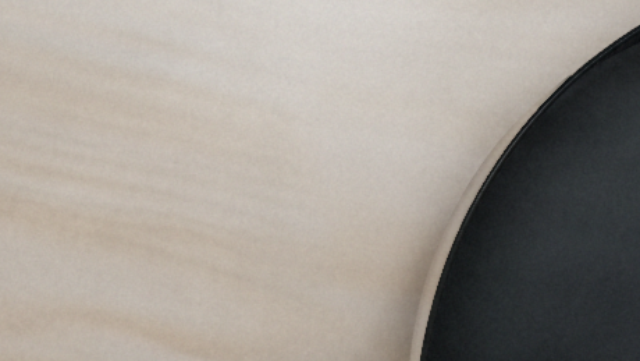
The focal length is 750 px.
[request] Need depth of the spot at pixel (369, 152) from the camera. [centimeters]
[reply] 14.9 centimetres
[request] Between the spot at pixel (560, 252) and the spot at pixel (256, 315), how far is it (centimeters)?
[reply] 6.1 centimetres
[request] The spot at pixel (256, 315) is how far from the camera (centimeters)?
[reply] 15.0 centimetres
